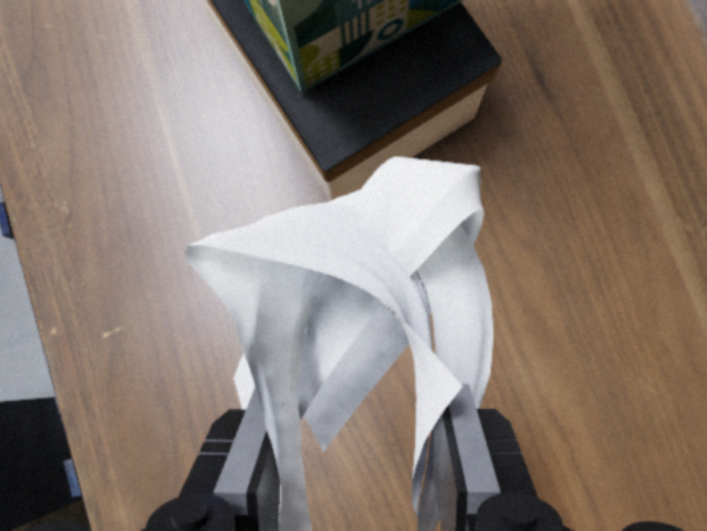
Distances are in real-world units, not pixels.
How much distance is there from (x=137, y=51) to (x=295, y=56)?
18.3 centimetres

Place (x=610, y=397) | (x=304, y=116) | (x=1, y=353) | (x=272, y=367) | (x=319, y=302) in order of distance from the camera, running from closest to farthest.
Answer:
(x=272, y=367), (x=319, y=302), (x=304, y=116), (x=610, y=397), (x=1, y=353)

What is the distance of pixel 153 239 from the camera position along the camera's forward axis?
428 millimetres

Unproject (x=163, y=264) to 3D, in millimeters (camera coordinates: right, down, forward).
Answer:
(-119, 0, 425)

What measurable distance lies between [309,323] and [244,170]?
300 millimetres

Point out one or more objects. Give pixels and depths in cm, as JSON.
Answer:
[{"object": "white tissue", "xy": [350, 324], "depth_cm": 14.0}, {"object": "black-lidded white box", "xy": [417, 61], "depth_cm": 35.3}]

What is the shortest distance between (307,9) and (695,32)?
0.968 ft

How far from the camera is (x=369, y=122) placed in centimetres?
34.9

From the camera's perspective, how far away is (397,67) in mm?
353

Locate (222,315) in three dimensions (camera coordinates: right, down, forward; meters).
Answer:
(-0.081, 0.031, 0.419)

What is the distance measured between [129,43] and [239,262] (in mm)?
383

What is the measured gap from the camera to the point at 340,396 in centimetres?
18.7

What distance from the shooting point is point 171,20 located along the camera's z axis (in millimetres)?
450

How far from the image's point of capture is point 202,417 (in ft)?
1.343

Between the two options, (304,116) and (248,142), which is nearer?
(304,116)

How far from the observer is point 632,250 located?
0.416 m

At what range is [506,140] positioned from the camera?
16.93 inches

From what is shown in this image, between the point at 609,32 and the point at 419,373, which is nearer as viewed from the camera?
the point at 419,373
